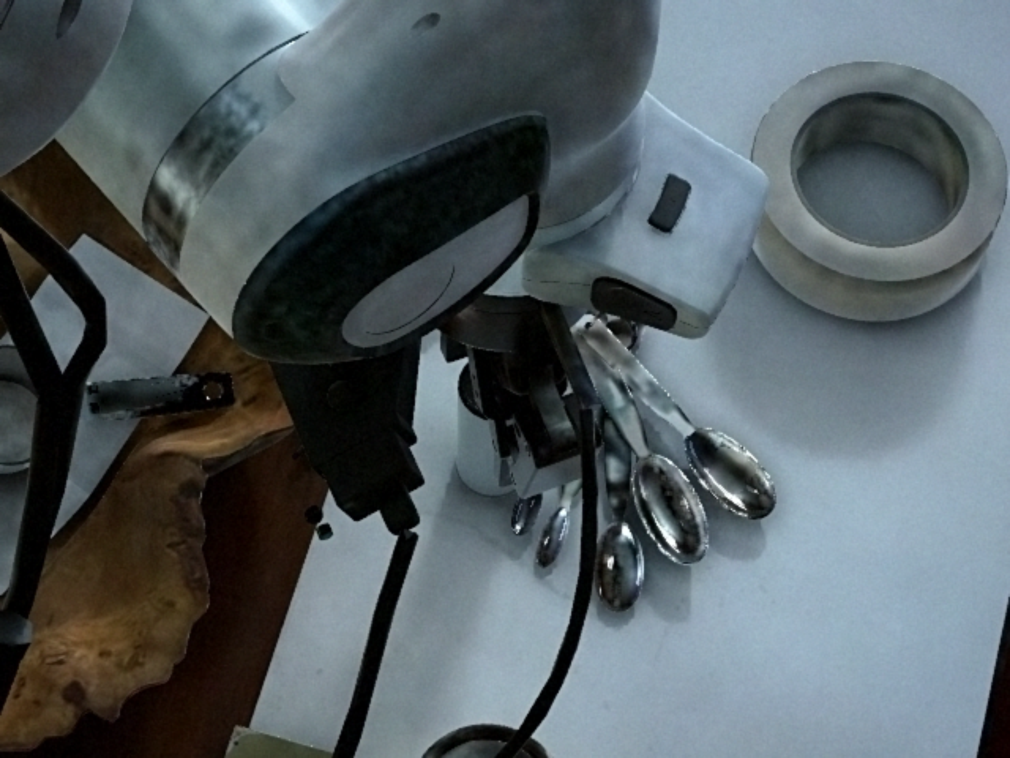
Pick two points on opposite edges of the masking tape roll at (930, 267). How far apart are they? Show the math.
Physical size: about 12.1 cm
Edge pixels: (875, 60), (884, 320)
Size in the image = sqrt((884 - 875)^2 + (320 - 60)^2) = 260 px
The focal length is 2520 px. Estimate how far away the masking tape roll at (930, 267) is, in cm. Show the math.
Distance from the camera = focal length * physical size / size in the image = 2520 * 12.1 / 260 = 117.3 cm
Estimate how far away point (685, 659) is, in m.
1.06
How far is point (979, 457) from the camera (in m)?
1.11
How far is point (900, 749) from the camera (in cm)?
104.8
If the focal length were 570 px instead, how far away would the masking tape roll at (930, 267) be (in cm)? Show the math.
Distance from the camera = focal length * physical size / size in the image = 570 * 12.1 / 260 = 26.5 cm
